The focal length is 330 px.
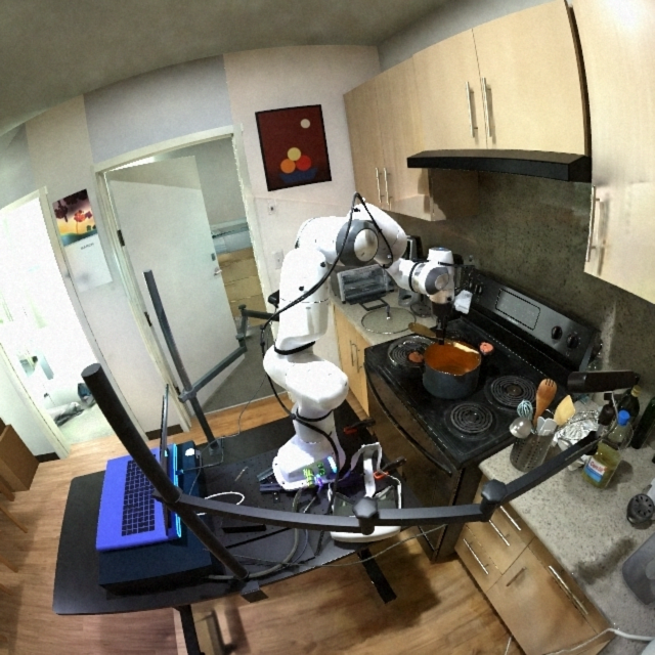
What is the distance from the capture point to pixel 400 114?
50.92 inches

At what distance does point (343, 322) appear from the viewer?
2215 millimetres

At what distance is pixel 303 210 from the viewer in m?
2.03

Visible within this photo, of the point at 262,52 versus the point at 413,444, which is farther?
the point at 262,52

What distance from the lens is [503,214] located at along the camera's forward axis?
128.6cm

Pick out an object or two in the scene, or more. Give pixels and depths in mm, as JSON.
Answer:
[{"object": "cabinet door", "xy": [416, 187], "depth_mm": 1404}]

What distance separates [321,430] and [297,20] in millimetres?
1869

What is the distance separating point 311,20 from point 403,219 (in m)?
1.43

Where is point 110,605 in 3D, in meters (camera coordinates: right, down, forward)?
(-0.608, 0.776, 0.540)

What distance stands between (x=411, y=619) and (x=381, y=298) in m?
1.87

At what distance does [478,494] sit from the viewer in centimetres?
100.9

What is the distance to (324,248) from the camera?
68.9 cm

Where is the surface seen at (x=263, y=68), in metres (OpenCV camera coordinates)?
(-0.389, -1.578, 1.547)

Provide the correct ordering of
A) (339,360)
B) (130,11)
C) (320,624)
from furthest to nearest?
(339,360), (320,624), (130,11)

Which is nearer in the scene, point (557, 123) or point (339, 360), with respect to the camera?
point (557, 123)

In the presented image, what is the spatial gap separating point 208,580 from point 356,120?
2254 mm

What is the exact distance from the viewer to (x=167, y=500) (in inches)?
17.84

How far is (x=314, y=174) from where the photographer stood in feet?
6.37
